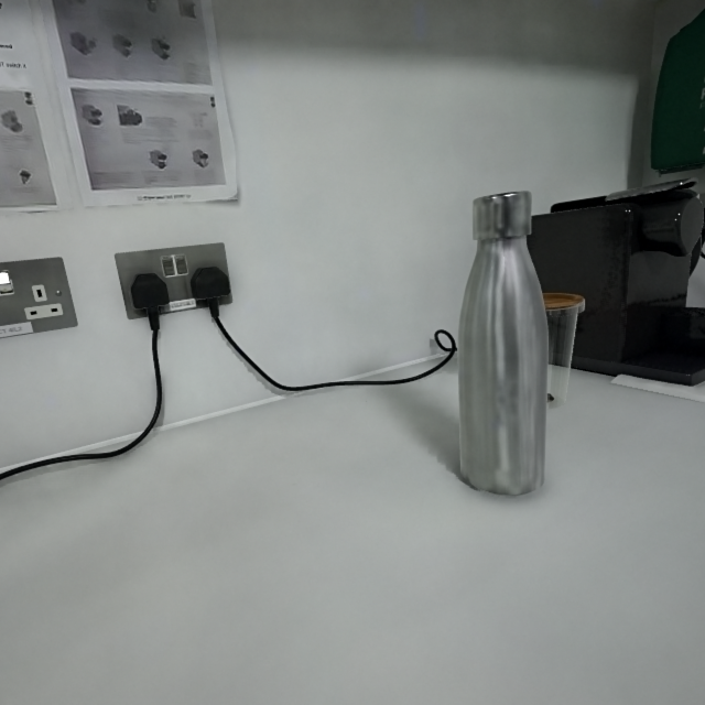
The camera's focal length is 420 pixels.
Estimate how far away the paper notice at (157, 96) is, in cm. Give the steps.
Physical size ≈ 20.1 cm
Endpoints: (63, 111), (223, 86)
Apparent size = sqrt((223 - 63)^2 + (111 - 86)^2) = 162 px
Distance from the camera = focal length * physical size / apparent size = 420 * 20.1 / 162 = 52.1 cm
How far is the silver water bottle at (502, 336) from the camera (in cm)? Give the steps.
Physical size ≈ 21.3 cm
Endpoints: (502, 237), (502, 495)
Apparent size = 495 - 237 = 258 px
Distance from the camera = focal length * physical size / apparent size = 420 * 21.3 / 258 = 34.7 cm
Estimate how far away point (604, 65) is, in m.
0.880
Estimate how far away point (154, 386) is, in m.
0.589
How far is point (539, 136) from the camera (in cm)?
83.2
